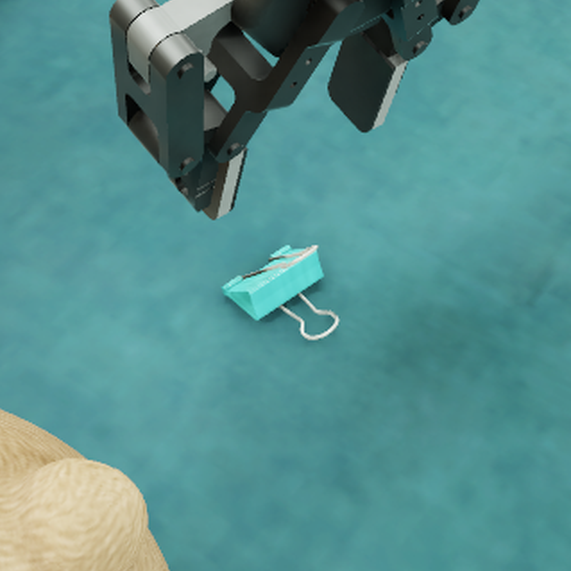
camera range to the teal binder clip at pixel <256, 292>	52.7 centimetres.
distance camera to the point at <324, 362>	52.2 centimetres.
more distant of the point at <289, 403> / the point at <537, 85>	The point at <537, 85>.
